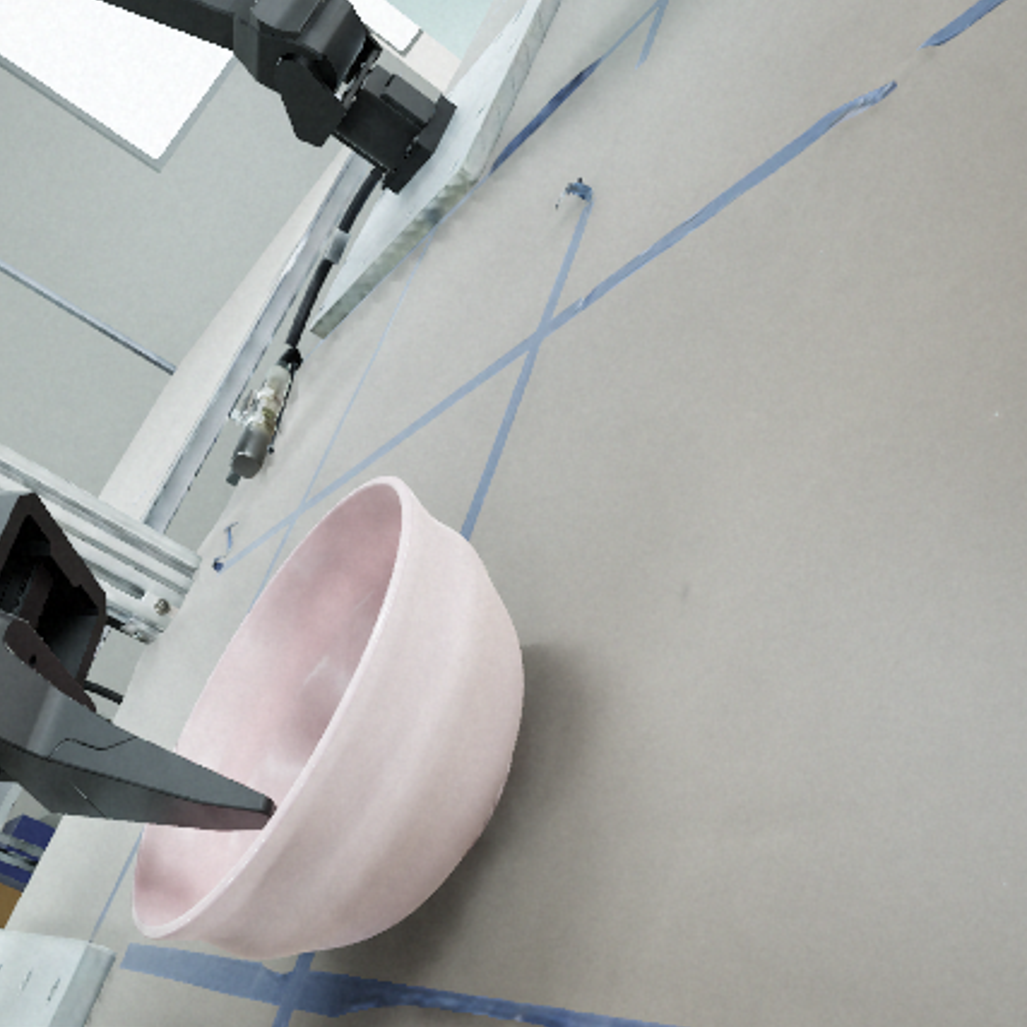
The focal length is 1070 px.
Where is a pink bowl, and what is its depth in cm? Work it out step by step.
Pixel: (400, 720)
Edge pixels: (237, 956), (463, 536)
Size in pixels = √((463 - 237)² + (956 - 536)²) = 477 px
Actual size ≈ 10.3 cm
Distance from the camera = focal length × actual size / size in pixels = 1070 × 10.3 / 477 = 23.1 cm
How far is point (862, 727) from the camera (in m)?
0.173
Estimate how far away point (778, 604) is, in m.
0.208
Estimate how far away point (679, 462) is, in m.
0.271
